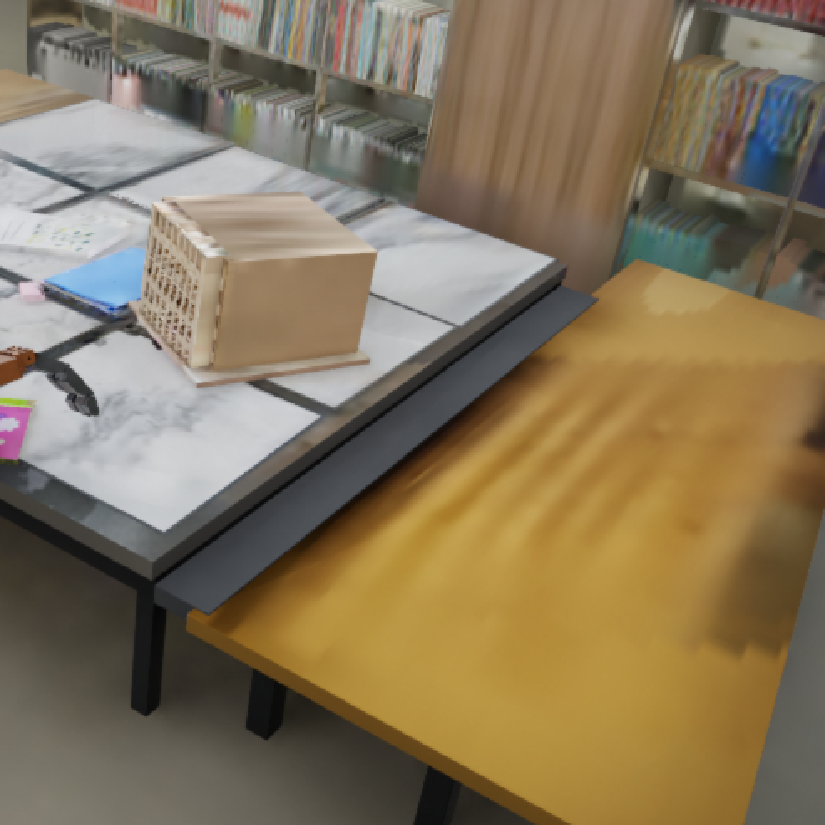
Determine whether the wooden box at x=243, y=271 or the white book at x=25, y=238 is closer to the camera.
The wooden box.

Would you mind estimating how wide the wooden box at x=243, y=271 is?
0.53 m.

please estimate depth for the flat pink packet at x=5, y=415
2.29 m.

